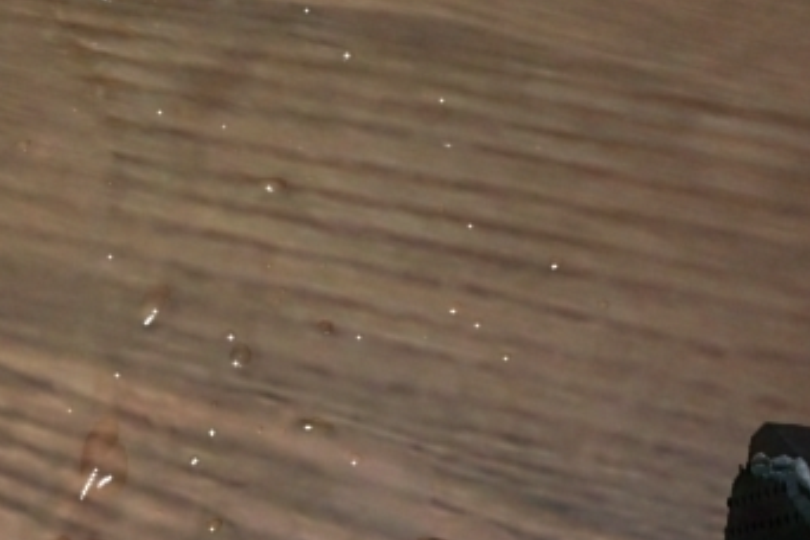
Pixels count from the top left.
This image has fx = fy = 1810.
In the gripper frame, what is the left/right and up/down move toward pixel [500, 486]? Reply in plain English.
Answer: The alignment correction needed for pixel [500, 486] in the gripper's frame is 0.050 m to the right and 0.163 m down.
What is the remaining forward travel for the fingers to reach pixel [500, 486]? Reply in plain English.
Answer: In the pointing direction, the distance still to close between the jaws and pixel [500, 486] is 0.194 m.
